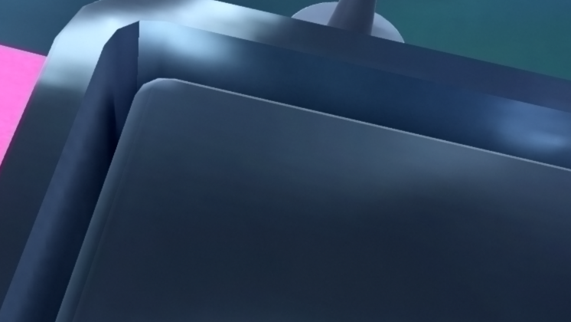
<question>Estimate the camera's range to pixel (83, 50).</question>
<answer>About 19.1 cm</answer>
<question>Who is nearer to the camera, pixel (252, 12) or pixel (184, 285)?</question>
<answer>Pixel (184, 285)</answer>
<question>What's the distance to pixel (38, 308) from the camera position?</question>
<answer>About 18.4 cm</answer>
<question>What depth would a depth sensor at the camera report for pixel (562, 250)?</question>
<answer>About 18.5 cm</answer>
